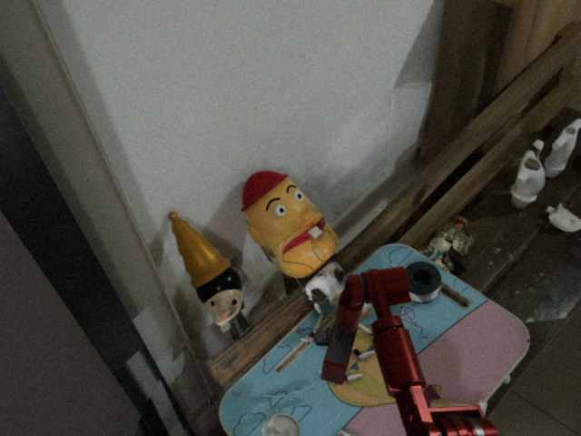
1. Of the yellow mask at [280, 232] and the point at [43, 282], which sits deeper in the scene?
The yellow mask at [280, 232], I'd say.
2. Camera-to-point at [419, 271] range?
That's 1.47 metres.
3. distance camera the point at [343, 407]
The depth is 1.33 metres.
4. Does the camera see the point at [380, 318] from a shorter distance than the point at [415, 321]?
Yes.
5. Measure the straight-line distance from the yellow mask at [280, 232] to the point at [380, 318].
Around 0.44 metres.
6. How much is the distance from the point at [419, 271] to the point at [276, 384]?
That's roughly 0.41 metres.
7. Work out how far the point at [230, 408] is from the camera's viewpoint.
Close to 1.35 metres.
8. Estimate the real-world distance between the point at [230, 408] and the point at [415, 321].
Estimated: 0.44 metres.
